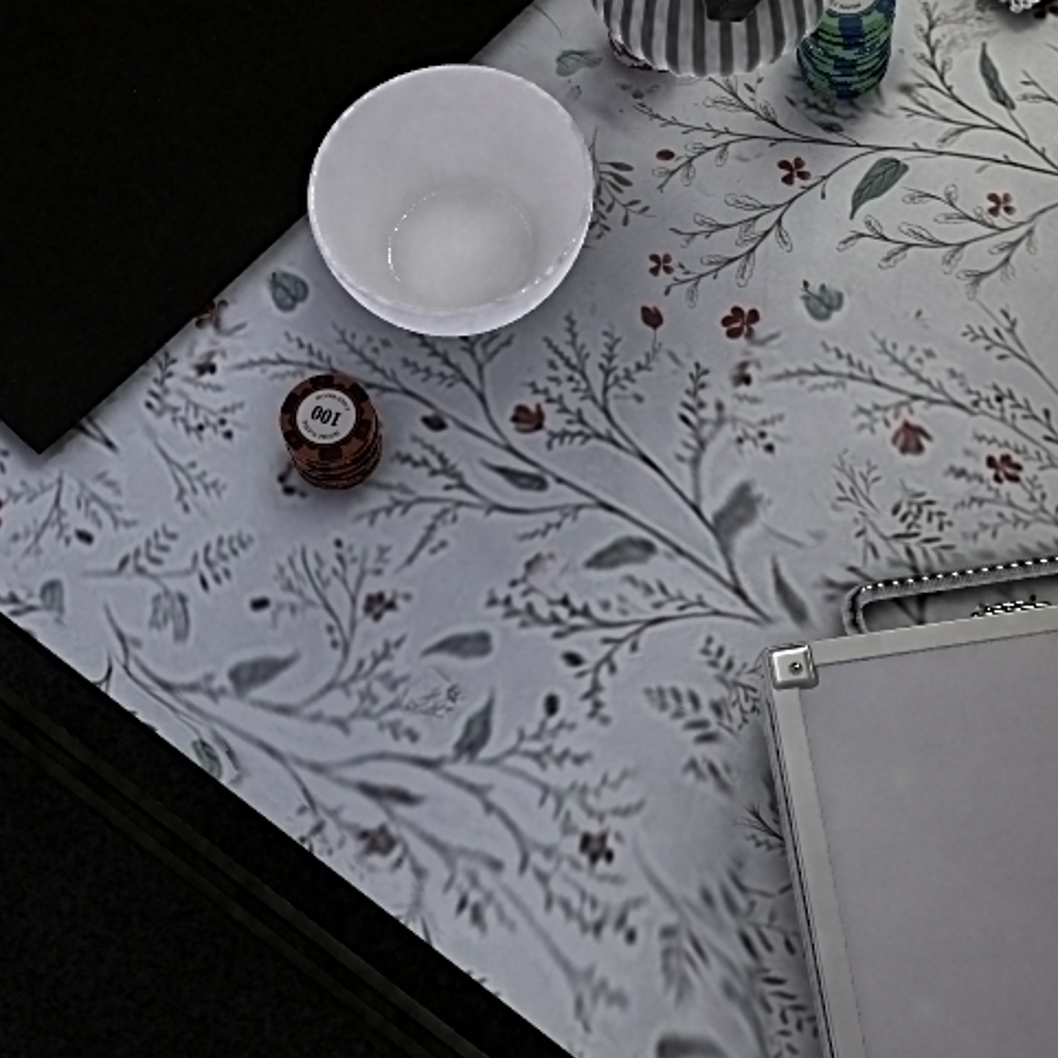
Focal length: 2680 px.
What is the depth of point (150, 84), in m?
1.243
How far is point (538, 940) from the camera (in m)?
1.082
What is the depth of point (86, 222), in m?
1.221
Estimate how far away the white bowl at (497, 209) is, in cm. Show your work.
Physical size ≈ 12.4 cm
Edges: (353, 296), (552, 96)
Apparent size = √((552 - 353)² + (296 - 96)²) = 282 px
Distance from the camera = focal length · physical size / apparent size = 2680 · 12.4 / 282 = 117.8 cm
